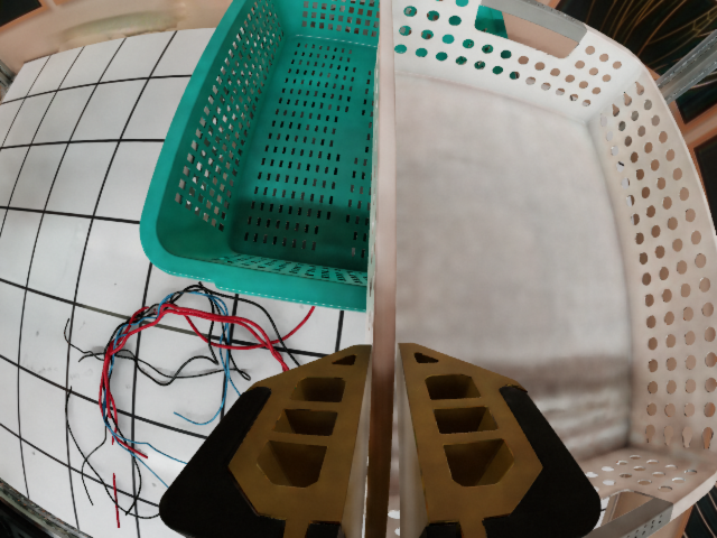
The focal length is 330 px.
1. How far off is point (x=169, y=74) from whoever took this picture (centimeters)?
Roughly 33.6 centimeters
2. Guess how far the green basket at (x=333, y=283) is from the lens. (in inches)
Roughly 7.6 inches
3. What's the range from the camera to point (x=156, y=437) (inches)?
Roughly 10.4 inches
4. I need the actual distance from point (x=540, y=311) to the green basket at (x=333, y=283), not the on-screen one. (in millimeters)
Roughly 124 millimeters
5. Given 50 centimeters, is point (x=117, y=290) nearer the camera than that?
Yes
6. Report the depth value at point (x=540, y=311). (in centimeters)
Roughly 17.6 centimeters
